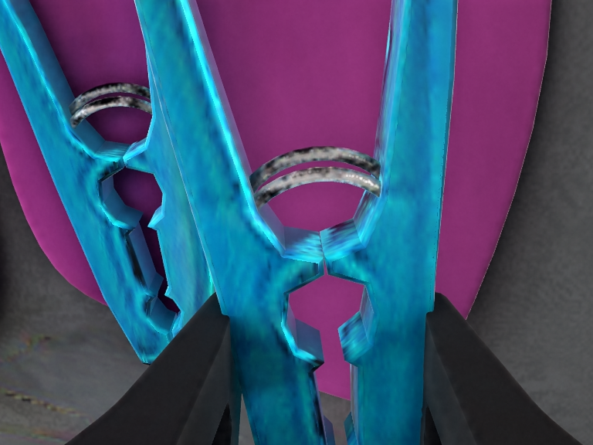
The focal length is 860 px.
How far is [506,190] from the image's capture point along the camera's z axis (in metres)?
0.161

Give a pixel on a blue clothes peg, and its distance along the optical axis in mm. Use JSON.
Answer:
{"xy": [262, 334], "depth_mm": 104}

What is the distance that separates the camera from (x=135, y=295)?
164mm

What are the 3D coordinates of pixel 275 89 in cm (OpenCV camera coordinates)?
(-0.4, -2.4, 15.5)

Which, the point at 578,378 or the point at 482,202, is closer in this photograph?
the point at 482,202

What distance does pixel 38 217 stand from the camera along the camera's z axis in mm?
168

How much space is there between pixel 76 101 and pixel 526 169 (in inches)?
3.40

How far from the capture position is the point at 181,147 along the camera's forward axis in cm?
9.6

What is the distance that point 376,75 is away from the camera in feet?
0.504

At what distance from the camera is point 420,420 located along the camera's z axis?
4.27 inches

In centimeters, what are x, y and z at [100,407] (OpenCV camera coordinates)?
(-4.4, 4.2, 19.7)

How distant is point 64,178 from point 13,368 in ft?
0.196

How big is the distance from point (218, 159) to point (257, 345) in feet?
0.077

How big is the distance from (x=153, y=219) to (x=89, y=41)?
0.111ft

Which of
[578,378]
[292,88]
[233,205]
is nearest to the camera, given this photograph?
[233,205]

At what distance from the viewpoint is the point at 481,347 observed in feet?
0.307

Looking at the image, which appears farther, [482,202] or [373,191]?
[482,202]

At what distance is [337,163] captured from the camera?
160 millimetres
